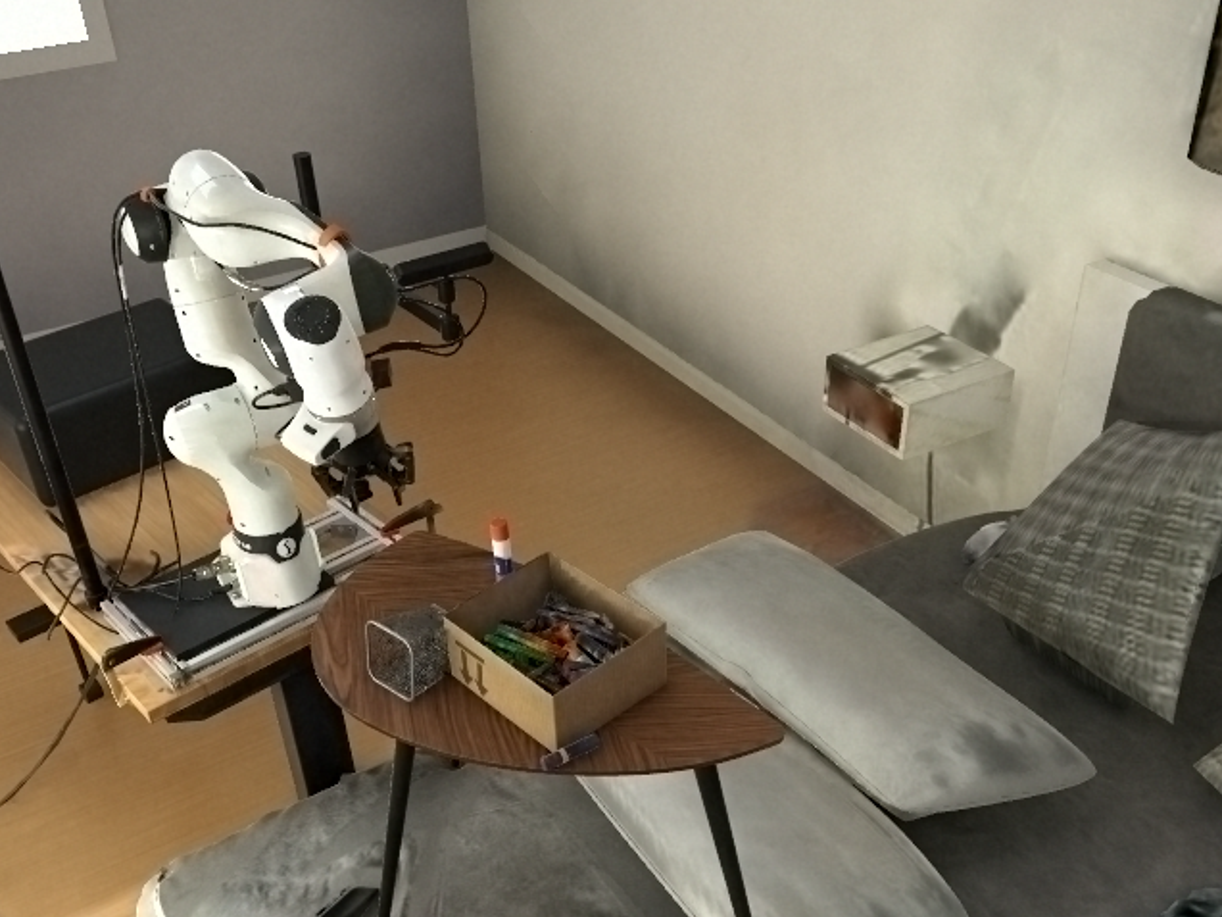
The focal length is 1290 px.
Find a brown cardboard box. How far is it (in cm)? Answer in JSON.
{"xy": [500, 681], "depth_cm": 168.0}
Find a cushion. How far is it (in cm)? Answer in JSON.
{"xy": [1130, 627], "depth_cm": 218.9}
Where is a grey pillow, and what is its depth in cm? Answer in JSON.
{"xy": [825, 629], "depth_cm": 216.3}
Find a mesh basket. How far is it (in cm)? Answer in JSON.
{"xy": [437, 619], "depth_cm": 177.8}
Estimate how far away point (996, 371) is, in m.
3.140
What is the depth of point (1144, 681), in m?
2.169
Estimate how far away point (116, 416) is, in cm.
260.0
